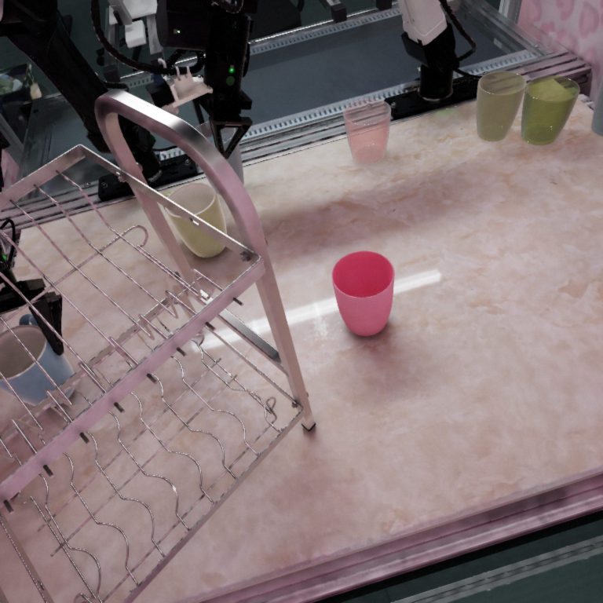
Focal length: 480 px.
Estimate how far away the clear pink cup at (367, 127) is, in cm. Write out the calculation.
Real size ≈ 11.4 cm
Edges: (367, 98), (367, 164)
Size in the image = 164 − 98 = 66 px
Distance from the camera = focal length × real size / size in the image = 480 × 11.4 / 66 = 82.9 cm
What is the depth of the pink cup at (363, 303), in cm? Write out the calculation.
Real size ≈ 11.6 cm
Edges: (363, 250), (363, 335)
Size in the image = 335 − 250 = 85 px
Distance from the camera = focal length × real size / size in the image = 480 × 11.6 / 85 = 65.5 cm
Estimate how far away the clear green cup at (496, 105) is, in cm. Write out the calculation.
Real size ≈ 7.2 cm
Edges: (476, 100), (518, 111)
Size in the image = √((518 − 476)² + (111 − 100)²) = 43 px
Distance from the camera = focal length × real size / size in the image = 480 × 7.2 / 43 = 80.4 cm
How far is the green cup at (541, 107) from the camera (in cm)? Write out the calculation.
Real size ≈ 8.0 cm
Edges: (523, 100), (568, 119)
Size in the image = √((568 − 523)² + (119 − 100)²) = 49 px
Distance from the camera = focal length × real size / size in the image = 480 × 8.0 / 49 = 78.4 cm
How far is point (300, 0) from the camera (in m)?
2.108
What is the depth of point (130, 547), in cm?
53.7
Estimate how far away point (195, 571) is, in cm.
51.3
